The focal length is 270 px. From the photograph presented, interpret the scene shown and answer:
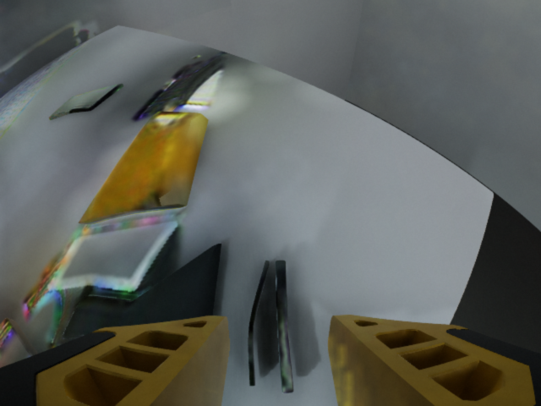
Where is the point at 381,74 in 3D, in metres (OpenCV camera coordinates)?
(0.566, -0.656, 1.180)

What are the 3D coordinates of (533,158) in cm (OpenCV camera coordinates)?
(121.6, -20.5, 80.4)

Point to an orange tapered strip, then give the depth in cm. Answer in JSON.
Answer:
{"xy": [174, 139], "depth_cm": 15.1}

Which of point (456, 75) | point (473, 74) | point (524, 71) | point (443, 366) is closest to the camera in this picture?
point (443, 366)

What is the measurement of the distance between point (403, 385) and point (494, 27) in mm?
1270

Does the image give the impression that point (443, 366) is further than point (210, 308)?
No

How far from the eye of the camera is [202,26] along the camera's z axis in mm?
541

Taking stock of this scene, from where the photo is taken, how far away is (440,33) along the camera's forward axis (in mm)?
824

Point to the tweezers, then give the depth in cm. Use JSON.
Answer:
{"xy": [283, 306], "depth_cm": 10.4}

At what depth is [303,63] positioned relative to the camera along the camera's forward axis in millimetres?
949

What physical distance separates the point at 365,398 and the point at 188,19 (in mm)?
683

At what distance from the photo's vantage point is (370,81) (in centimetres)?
125.7

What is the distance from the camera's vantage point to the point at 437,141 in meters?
1.190

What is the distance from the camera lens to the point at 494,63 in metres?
0.730

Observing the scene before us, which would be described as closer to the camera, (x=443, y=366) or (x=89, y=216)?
(x=443, y=366)

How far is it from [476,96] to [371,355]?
52.40 inches

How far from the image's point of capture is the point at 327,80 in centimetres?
116.9

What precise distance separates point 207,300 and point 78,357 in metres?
0.079

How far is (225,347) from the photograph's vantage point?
0.232ft
